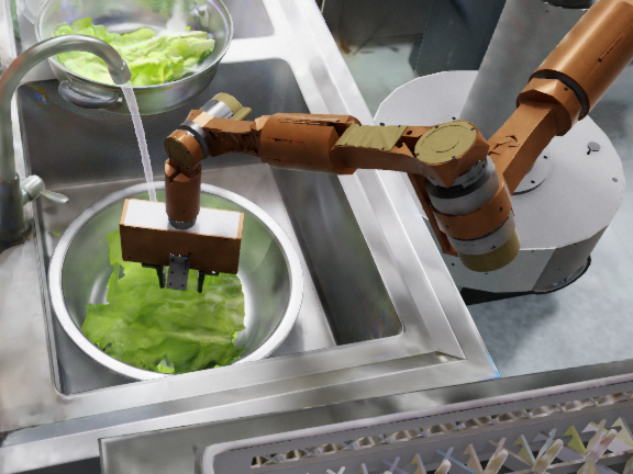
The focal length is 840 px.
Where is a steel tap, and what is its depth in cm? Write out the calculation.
Location: (9, 209)
Opposite edges: (16, 241), (20, 182)
Size in the image = √((20 − 16)² + (241 − 182)²) = 59 px
True size ≈ 7.2 cm
Depth = focal length × true size / size in the image = 840 × 7.2 / 59 = 102.5 cm
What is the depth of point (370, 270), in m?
1.06
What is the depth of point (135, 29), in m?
1.29
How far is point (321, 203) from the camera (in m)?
1.22
